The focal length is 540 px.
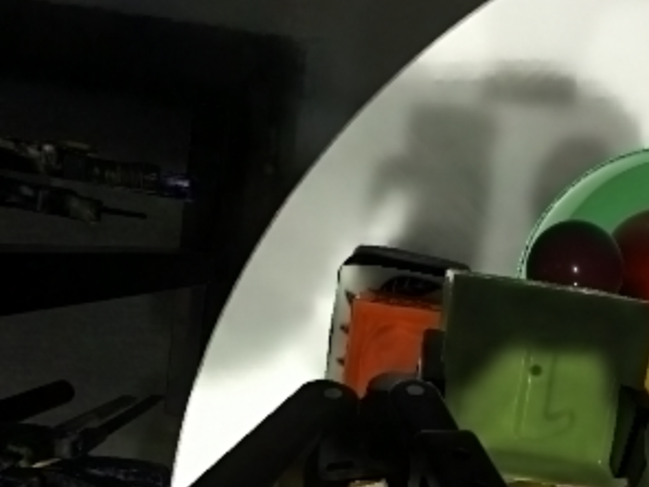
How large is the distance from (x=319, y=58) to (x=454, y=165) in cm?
83.0

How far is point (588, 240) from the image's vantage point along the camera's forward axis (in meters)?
0.267

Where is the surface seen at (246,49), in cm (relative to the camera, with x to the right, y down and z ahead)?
(-12.7, -36.2, 115.9)

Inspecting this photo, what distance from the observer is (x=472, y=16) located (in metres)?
0.358

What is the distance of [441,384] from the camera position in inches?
4.92

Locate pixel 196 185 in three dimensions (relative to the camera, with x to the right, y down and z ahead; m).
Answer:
(-0.087, -0.038, 0.431)

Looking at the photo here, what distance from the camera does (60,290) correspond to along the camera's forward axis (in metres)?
0.624

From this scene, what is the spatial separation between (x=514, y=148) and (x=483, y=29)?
0.076 meters

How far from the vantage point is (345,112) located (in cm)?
111.8

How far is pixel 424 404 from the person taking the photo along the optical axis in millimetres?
112

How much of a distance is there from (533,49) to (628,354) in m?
0.275

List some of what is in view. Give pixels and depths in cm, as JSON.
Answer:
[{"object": "yellow-green block", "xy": [544, 393], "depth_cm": 13.1}]

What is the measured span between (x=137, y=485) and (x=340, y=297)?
0.266 metres

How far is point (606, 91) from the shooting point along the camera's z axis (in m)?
0.340

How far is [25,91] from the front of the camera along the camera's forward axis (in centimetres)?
125.1
